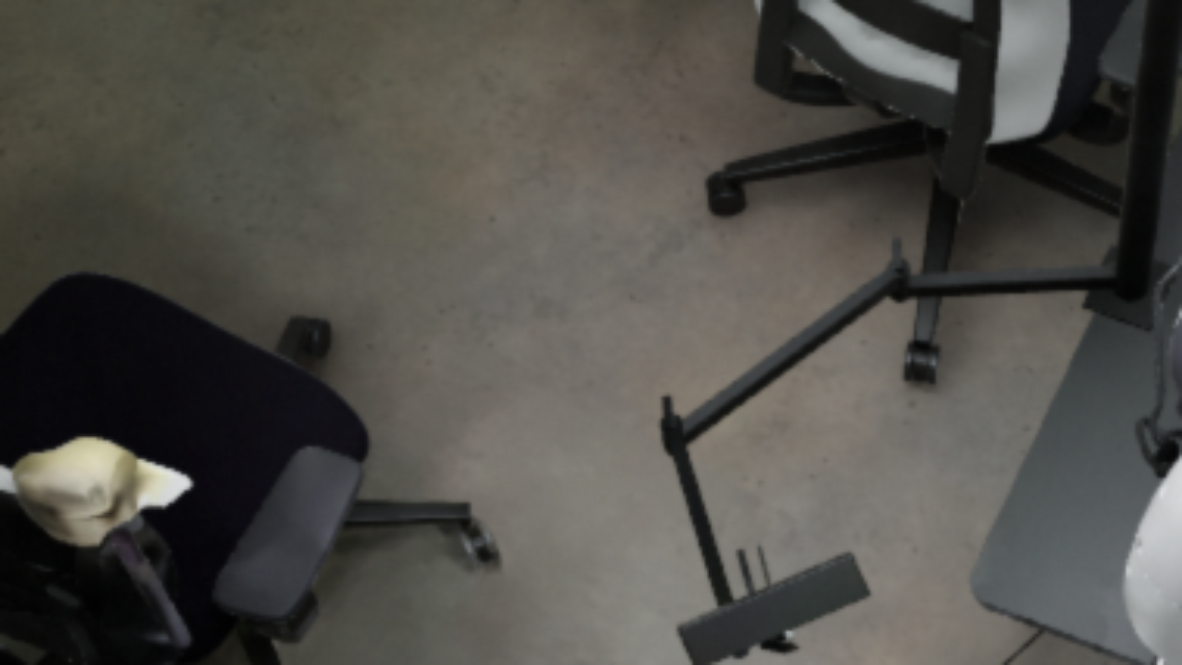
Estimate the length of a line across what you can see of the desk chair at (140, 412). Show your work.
Real span ≈ 55.8 cm
Edge pixels: (59, 278), (279, 642)
Span in pixels = sqrt((279 - 59)^2 + (642 - 278)^2) = 425 px
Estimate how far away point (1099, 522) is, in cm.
223.1
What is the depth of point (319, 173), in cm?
341.4
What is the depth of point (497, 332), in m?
3.28
